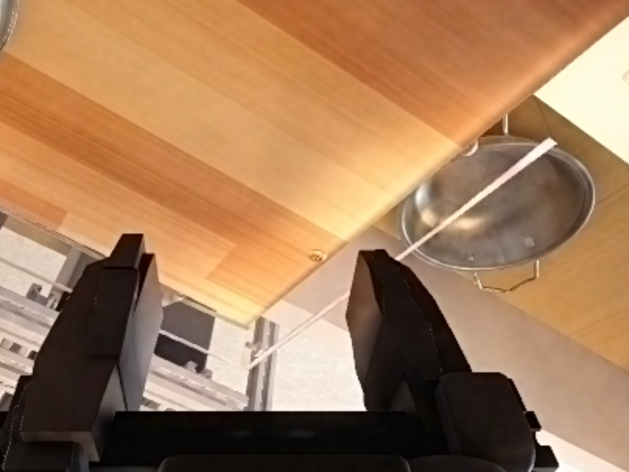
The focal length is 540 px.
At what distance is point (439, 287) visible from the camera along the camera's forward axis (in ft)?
1.209

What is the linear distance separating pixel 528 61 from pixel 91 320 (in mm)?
141

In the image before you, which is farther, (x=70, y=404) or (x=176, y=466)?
(x=70, y=404)

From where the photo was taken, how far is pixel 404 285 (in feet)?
0.383

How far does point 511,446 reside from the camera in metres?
0.090

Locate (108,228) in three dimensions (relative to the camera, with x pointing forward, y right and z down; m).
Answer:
(0.224, -0.090, -0.003)

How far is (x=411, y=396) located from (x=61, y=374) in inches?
2.39

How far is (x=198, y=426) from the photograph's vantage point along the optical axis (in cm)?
9.4

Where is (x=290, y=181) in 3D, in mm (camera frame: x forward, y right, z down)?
(203, -10, -20)

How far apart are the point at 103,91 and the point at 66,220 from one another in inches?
2.84

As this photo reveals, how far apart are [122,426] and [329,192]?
0.130 meters

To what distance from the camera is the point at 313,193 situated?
0.207 m

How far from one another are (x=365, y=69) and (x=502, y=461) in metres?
0.118

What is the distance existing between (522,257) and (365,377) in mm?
241

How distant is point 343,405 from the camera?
1.400 metres

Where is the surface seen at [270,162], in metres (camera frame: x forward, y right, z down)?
(0.197, -0.017, -0.027)

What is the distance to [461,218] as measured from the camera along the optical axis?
351 millimetres

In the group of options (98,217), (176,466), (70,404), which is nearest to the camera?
(176,466)

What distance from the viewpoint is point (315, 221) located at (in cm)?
21.7

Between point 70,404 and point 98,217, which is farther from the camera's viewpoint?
point 98,217

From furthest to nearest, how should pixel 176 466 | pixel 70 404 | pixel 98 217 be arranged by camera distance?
pixel 98 217 > pixel 70 404 > pixel 176 466

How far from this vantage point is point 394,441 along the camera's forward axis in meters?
0.101
